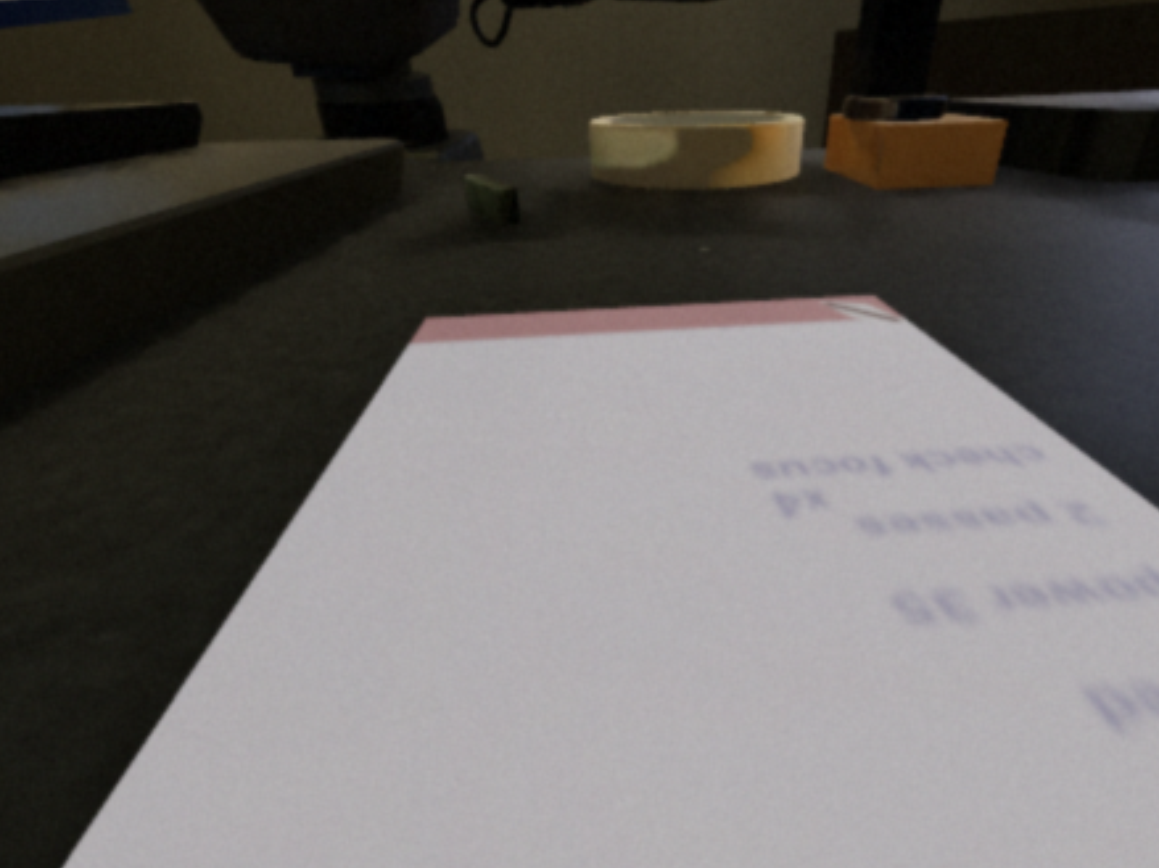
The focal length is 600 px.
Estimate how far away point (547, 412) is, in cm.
7.8
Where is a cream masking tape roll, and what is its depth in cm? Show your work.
Pixel: (703, 151)
Endpoints: (592, 150), (799, 150)
Apparent span = 799 - 592 = 207 px
Real span ≈ 8.5 cm
Distance = focal length · real span / apparent span = 600 · 8.5 / 207 = 24.6 cm
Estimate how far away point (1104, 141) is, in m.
0.225
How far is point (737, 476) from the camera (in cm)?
6.5
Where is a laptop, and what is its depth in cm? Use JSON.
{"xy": [19, 141], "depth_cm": 15.9}
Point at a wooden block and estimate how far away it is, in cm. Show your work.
Pixel: (946, 151)
Endpoints: (826, 151), (999, 151)
Apparent span = 999 - 826 = 173 px
Real span ≈ 6.8 cm
Distance = focal length · real span / apparent span = 600 · 6.8 / 173 = 23.6 cm
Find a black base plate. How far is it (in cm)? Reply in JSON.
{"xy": [1118, 120], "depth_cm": 22.0}
